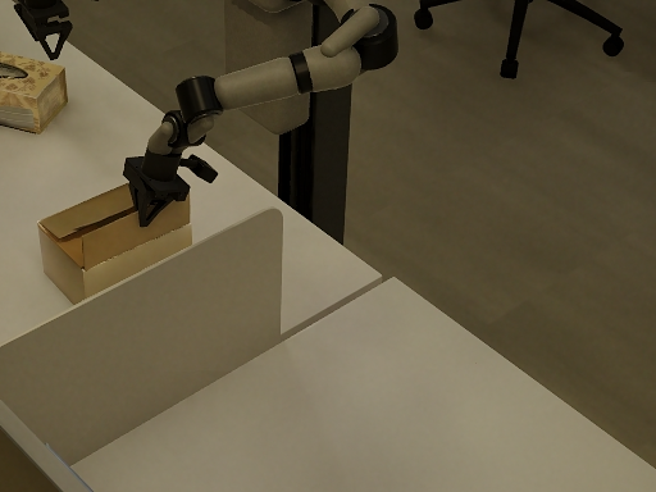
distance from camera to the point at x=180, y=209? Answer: 2.36 m
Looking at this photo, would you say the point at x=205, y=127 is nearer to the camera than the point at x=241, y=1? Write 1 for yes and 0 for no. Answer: 1
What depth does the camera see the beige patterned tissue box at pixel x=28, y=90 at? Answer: 2.74 m
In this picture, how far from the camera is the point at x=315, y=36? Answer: 2.70 m
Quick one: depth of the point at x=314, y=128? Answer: 2.83 m
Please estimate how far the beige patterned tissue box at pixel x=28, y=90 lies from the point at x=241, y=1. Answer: 0.46 m
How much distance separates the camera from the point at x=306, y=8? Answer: 2.57 m
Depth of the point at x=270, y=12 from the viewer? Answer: 2.52 m
